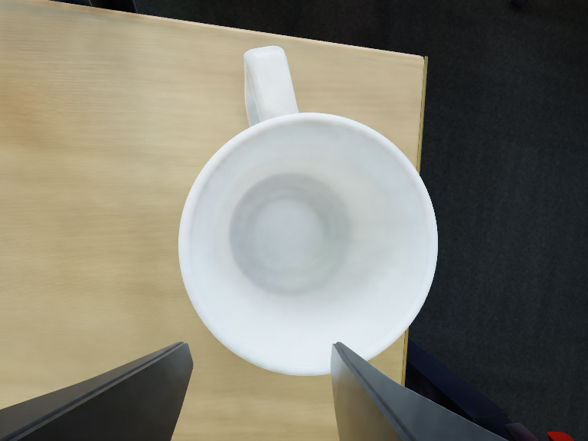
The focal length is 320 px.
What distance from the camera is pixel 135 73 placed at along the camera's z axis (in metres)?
0.19

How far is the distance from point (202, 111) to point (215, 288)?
0.388 ft

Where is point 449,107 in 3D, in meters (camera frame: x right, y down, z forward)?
(0.487, -0.353, 1.009)

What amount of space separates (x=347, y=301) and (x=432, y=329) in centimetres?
99.0

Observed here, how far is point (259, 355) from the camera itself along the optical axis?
0.377 ft

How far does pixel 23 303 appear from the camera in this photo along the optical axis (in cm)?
18.4

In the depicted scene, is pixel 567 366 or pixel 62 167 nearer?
pixel 62 167

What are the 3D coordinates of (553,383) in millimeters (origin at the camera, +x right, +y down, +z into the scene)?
(860, 538, 1068)

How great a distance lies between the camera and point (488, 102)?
3.367 feet

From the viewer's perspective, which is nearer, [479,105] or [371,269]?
[371,269]

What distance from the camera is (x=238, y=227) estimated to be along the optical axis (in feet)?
0.62

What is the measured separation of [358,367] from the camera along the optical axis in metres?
0.07

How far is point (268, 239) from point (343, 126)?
0.10 m

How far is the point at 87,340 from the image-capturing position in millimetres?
189

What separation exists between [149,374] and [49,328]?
16.1cm

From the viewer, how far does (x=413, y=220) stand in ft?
0.43

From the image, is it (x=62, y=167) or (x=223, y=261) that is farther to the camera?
(x=62, y=167)
